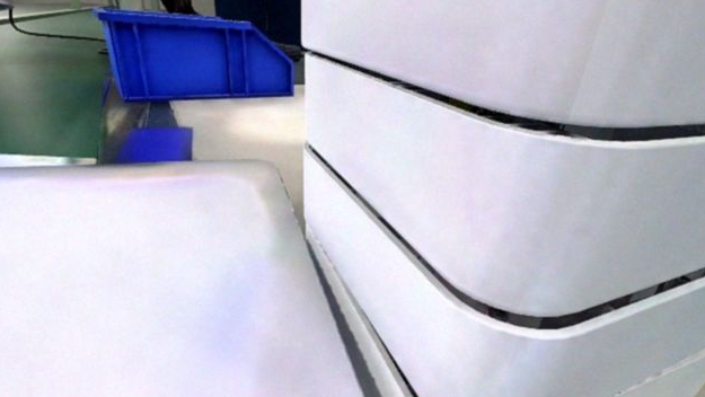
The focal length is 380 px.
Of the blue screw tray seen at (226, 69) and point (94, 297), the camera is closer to point (94, 297).
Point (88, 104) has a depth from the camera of 33 cm.
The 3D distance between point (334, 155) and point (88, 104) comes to 33 cm.
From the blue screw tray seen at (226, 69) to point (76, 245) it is 32 cm.
